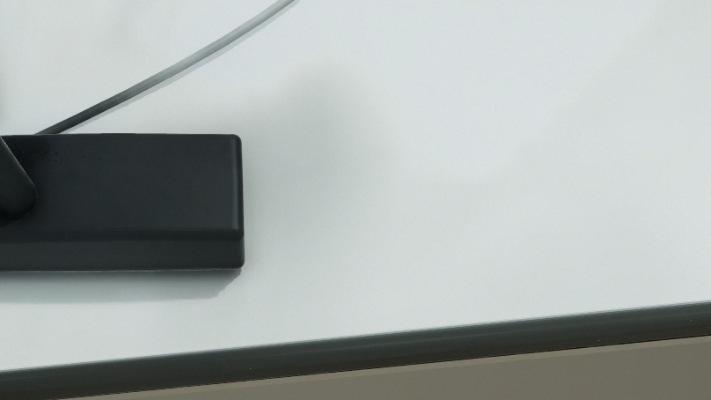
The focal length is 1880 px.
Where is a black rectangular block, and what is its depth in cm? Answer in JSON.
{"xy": [172, 181], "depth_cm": 80.7}
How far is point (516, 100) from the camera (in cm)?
86.5
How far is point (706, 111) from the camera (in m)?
0.860
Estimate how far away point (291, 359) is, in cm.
81.7
